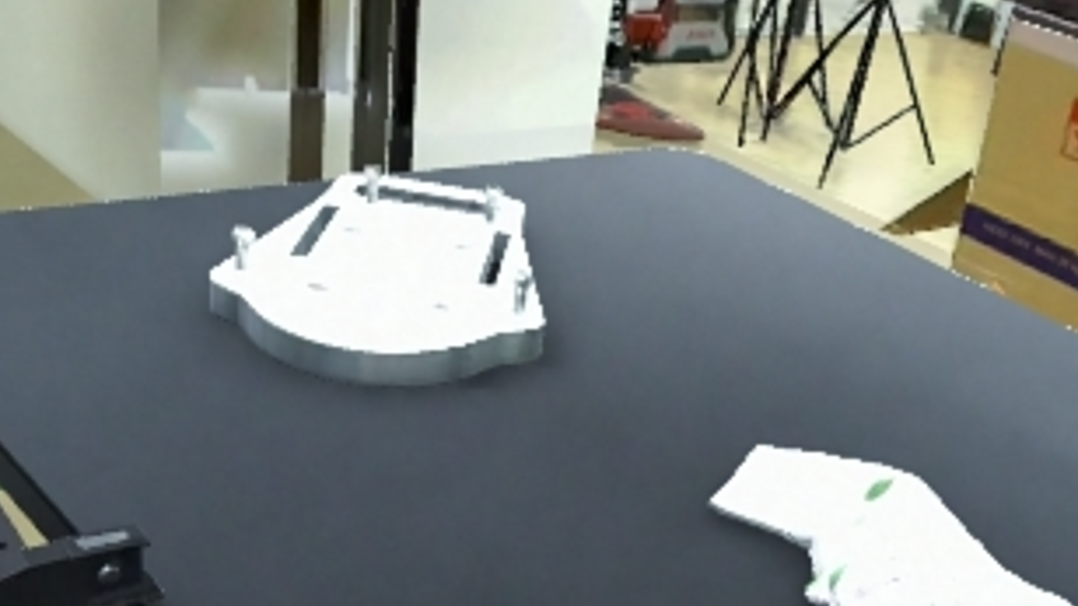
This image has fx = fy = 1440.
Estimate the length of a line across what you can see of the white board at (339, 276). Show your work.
Physical size ≈ 18.1 cm
Edge pixels: (210, 276), (532, 276)
Apparent size = 532 − 210 = 322 px
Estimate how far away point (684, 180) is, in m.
1.18
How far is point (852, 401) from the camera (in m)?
0.86
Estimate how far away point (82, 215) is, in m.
0.91
